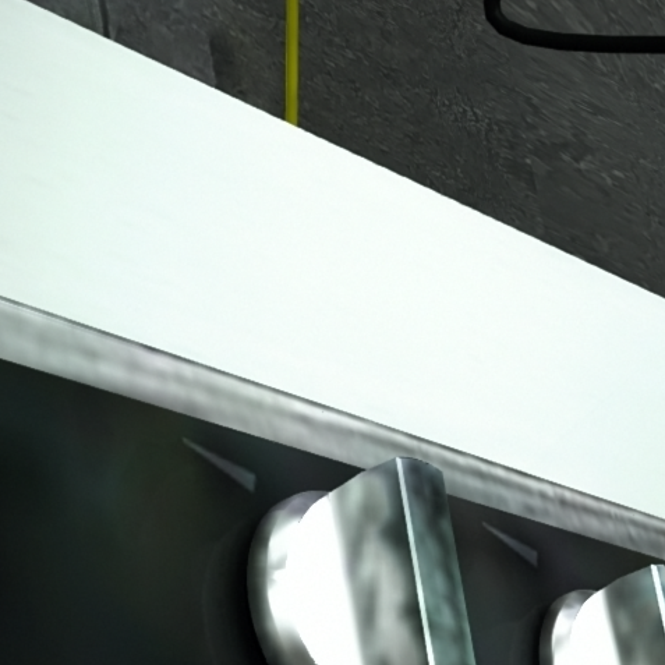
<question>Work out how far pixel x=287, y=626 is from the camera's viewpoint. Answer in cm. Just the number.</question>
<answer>32.7</answer>
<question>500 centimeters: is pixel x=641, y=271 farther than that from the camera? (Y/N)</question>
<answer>N</answer>
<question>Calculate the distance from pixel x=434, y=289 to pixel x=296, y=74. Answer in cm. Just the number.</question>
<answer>160.2</answer>
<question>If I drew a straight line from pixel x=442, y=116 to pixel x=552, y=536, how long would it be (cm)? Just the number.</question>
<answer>189.1</answer>
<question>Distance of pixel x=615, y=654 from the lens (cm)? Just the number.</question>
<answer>39.3</answer>
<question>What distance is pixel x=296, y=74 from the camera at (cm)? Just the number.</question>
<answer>201.3</answer>
